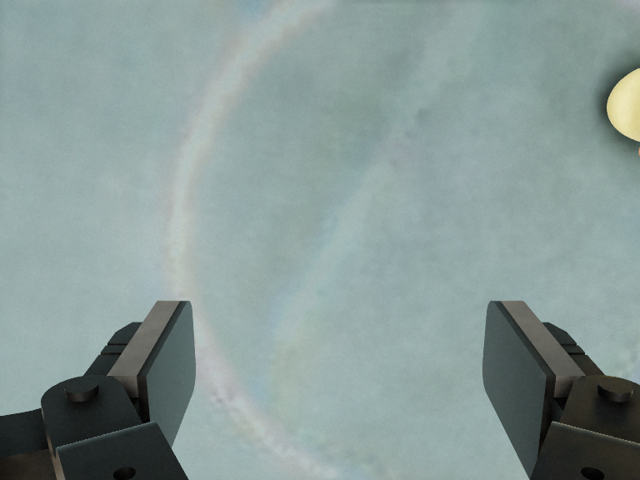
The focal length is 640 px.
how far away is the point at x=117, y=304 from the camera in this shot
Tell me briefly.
About 24.5 cm from the camera.
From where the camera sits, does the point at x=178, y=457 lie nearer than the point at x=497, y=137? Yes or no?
No.
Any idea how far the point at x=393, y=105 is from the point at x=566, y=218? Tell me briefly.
About 7.7 cm.
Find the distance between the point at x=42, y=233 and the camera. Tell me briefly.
23.7 cm or so.
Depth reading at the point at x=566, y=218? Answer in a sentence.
I'd say 23.5 cm.
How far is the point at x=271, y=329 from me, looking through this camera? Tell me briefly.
Estimated at 24.8 cm.
